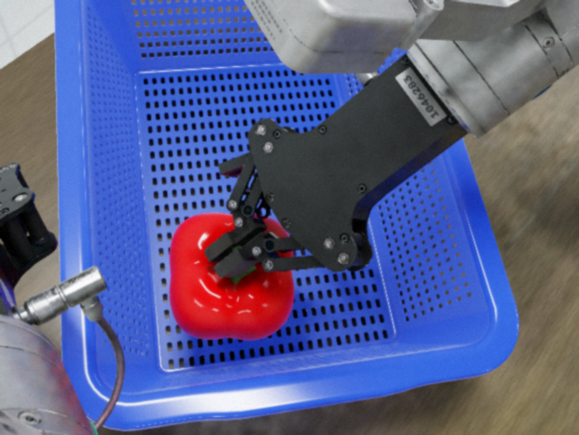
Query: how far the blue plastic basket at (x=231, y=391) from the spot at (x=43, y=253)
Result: ~14.1 cm
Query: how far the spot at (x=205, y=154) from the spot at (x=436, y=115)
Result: ~27.2 cm
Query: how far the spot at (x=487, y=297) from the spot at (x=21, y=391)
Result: ~30.6 cm
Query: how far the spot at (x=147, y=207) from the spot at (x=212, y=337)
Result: ~16.7 cm
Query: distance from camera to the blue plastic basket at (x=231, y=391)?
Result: ~34.4 cm
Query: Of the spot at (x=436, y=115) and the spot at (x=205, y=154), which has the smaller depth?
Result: the spot at (x=436, y=115)
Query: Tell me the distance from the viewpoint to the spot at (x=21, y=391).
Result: ~14.6 cm
